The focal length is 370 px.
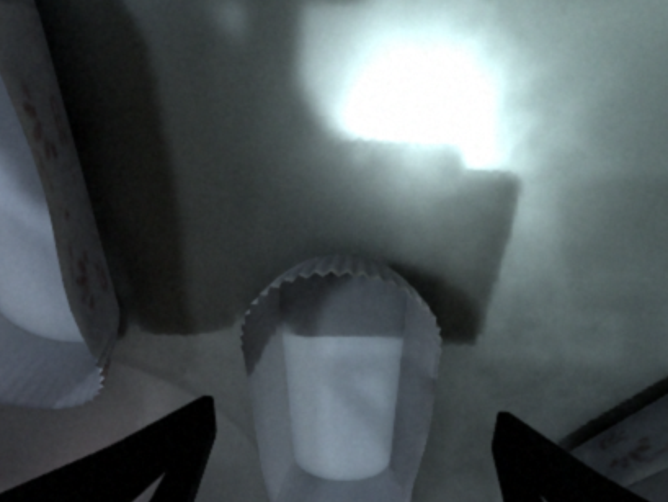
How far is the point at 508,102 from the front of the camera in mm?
103

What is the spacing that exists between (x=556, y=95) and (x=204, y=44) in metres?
0.099

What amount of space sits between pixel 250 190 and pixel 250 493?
0.573 ft

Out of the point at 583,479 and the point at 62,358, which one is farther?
the point at 62,358

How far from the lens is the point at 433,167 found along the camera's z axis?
114mm

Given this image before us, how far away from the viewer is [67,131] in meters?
0.113

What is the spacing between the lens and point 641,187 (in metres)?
0.111

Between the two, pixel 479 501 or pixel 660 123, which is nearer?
pixel 660 123

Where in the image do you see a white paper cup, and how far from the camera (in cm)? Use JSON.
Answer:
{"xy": [334, 349], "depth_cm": 15.0}

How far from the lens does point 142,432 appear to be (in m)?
0.084

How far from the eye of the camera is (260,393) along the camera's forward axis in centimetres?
13.5

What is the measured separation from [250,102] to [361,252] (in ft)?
0.194

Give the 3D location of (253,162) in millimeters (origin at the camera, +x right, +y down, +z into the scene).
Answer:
(-25, -27, 117)

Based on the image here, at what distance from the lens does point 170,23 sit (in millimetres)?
101

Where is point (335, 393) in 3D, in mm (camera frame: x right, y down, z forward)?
(1, 63, 163)

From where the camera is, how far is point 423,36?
0.098 meters

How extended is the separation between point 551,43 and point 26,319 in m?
0.205

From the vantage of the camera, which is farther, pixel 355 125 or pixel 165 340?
pixel 165 340
